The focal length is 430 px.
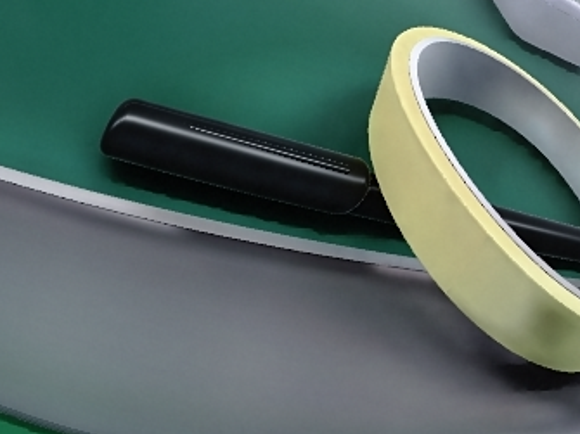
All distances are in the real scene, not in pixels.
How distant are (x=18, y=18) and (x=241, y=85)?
0.220 feet

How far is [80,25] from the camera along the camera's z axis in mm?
96

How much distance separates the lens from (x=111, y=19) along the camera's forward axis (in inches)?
3.92

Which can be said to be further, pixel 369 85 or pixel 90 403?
pixel 369 85

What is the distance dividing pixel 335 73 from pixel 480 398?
8.9 cm

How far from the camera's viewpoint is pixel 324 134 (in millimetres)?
99

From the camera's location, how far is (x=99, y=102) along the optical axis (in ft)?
0.281

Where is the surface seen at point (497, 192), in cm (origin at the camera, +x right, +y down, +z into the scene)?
(5.6, -0.6, 10.6)

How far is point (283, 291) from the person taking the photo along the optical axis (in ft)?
0.250

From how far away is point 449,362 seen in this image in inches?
3.01

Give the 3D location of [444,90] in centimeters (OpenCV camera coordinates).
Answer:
(4.3, -3.5, 10.9)

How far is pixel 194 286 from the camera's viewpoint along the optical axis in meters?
0.072

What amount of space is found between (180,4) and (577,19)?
16.9 centimetres

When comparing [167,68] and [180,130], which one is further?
[167,68]

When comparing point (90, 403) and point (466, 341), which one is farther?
point (466, 341)

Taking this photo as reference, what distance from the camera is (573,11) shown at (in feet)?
0.467

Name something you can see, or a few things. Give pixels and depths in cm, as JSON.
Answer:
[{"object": "yellow tape roll", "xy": [437, 201], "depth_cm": 6.4}]

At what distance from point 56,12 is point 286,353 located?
10.3 centimetres
